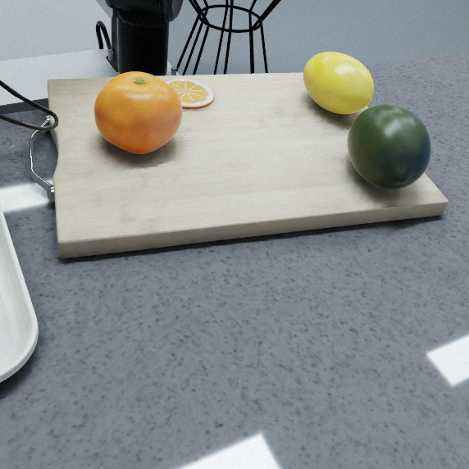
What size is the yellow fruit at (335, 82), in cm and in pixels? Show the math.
Real span: about 6.8 cm
Opposite edges: (304, 82), (373, 82)
Span in the image = 373 - 304 = 69 px
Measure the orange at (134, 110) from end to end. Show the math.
Real span: about 7.0 cm
Opposite edges: (99, 92), (176, 131)
Span in the image = sqrt((176 - 99)^2 + (131 - 92)^2) = 86 px
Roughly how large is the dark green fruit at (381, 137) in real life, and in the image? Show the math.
Real span: about 7.4 cm
Opposite edges: (358, 114), (420, 177)
Span in the image = sqrt((420 - 358)^2 + (177 - 114)^2) = 88 px
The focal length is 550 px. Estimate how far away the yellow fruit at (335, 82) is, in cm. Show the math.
Depth = focal length * real span / span in the image = 550 * 6.8 / 69 = 54.2 cm
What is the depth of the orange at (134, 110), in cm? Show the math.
Depth = focal length * real span / span in the image = 550 * 7.0 / 86 = 44.8 cm
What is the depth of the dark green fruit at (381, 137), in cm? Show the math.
Depth = focal length * real span / span in the image = 550 * 7.4 / 88 = 46.2 cm
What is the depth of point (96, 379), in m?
0.322
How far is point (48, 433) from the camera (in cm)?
29.5
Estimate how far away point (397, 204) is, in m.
0.457
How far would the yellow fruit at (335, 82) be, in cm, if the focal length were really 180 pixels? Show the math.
Depth = focal length * real span / span in the image = 180 * 6.8 / 69 = 17.7 cm
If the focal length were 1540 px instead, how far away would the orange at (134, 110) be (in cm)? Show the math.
Depth = focal length * real span / span in the image = 1540 * 7.0 / 86 = 125.3 cm
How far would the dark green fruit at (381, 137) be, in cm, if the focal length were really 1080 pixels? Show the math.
Depth = focal length * real span / span in the image = 1080 * 7.4 / 88 = 90.8 cm
